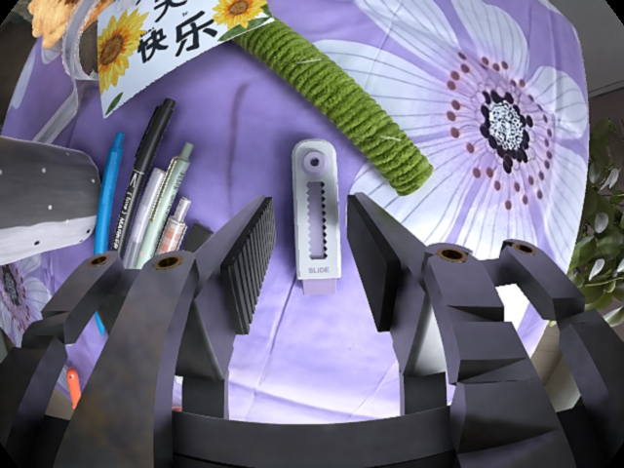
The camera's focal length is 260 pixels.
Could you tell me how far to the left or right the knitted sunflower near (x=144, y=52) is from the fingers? 0.092 m to the left
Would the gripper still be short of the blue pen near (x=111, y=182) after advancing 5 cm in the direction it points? no
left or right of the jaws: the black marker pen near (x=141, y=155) left
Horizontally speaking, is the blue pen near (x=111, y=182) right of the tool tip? no
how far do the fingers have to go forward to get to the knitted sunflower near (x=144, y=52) 0.020 m
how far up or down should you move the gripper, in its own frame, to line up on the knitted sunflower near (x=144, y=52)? 0.093 m up
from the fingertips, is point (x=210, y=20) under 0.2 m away yes
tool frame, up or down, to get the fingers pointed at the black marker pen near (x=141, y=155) up
